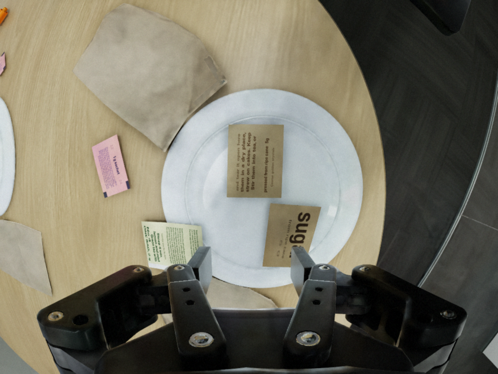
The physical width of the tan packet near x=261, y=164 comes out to 4.5 cm.
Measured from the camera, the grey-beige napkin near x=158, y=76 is 18.9 cm away.
